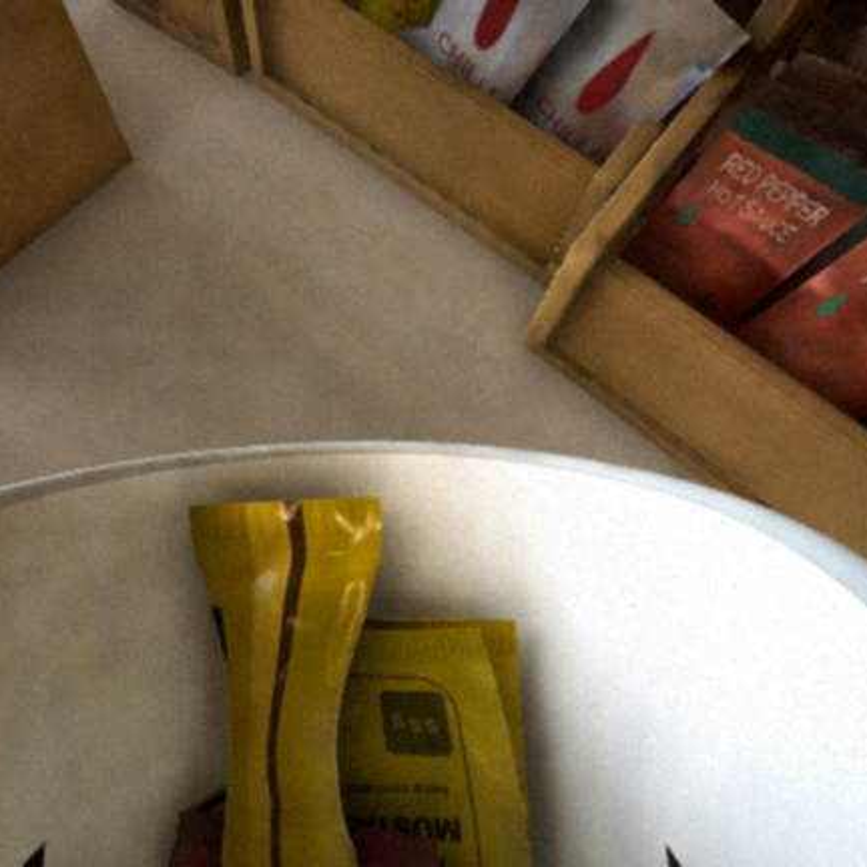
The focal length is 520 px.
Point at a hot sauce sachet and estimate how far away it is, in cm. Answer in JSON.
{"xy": [713, 239], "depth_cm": 14.3}
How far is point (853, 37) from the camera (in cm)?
13.3
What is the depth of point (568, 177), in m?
0.166
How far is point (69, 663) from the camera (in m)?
0.063
